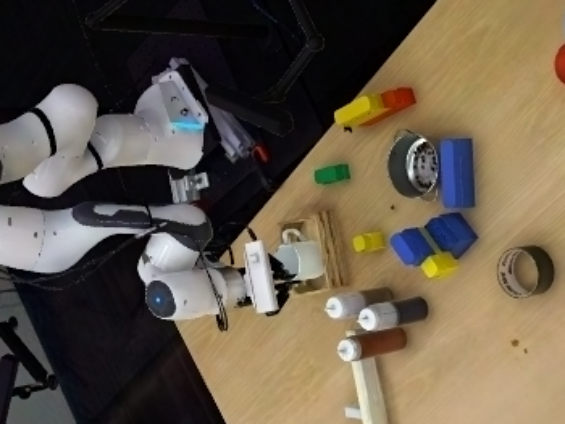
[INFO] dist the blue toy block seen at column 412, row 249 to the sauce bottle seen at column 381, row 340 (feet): 0.8
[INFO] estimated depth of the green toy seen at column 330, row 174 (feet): 7.2
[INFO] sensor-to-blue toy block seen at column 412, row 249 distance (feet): 6.3
